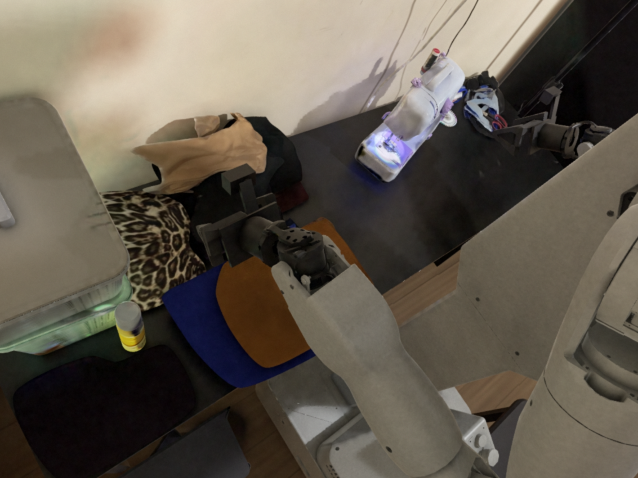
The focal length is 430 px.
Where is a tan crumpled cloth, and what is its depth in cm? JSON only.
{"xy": [177, 177], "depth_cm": 80.3}
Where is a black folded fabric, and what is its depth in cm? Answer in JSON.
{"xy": [80, 427], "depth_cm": 64.8}
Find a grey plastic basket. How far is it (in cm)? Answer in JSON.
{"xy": [8, 333], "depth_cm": 54.6}
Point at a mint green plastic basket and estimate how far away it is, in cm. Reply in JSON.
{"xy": [82, 329], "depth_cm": 69.5}
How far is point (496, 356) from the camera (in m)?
0.725
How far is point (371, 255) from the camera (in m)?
1.026
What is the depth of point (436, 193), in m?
1.186
